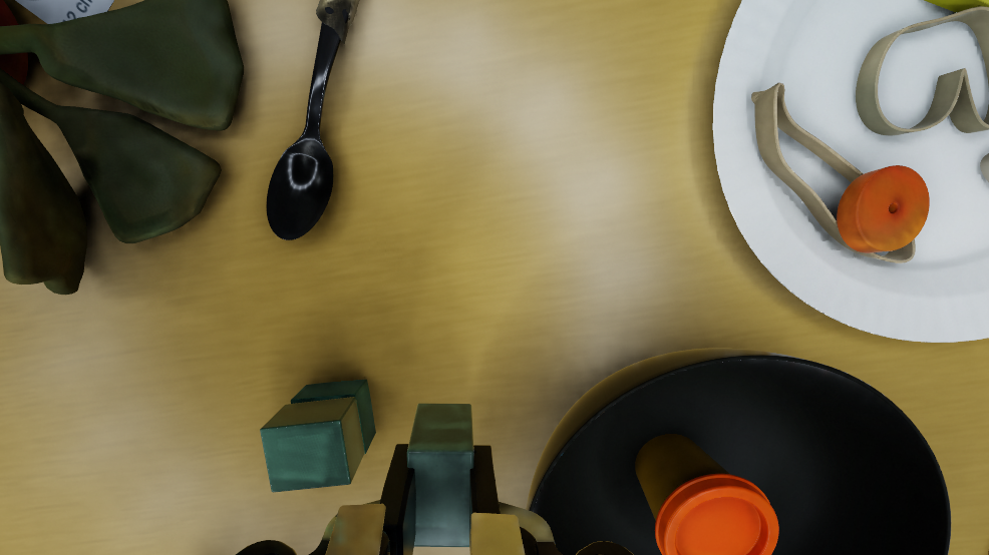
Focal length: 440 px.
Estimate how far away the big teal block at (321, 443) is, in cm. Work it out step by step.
Actual size: about 4.5 cm
Edges: (263, 450), (363, 439)
Apparent size = sqrt((363 - 263)^2 + (450 - 439)^2) = 101 px
Distance from the camera = focal length * actual size / apparent size = 440 * 4.5 / 101 = 19.6 cm
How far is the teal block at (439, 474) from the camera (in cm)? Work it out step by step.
Actual size: about 1.5 cm
Edges: (415, 474), (469, 474)
Apparent size = 469 - 415 = 54 px
Distance from the camera = focal length * actual size / apparent size = 440 * 1.5 / 54 = 12.2 cm
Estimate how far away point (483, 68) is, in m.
0.221
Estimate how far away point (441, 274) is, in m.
0.238
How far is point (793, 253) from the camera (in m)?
0.214
